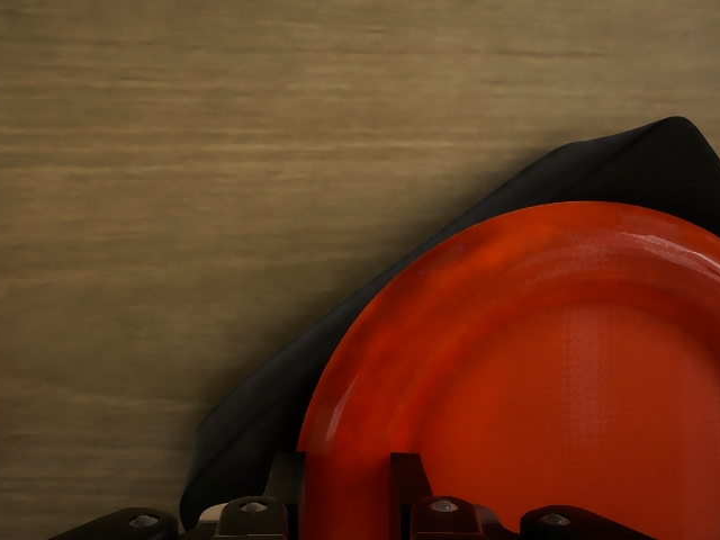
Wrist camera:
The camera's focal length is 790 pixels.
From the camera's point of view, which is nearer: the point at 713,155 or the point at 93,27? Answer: The point at 713,155
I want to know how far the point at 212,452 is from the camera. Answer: 19.6 centimeters
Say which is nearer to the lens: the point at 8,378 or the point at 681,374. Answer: The point at 681,374
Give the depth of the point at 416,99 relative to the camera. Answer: 26.3 centimeters
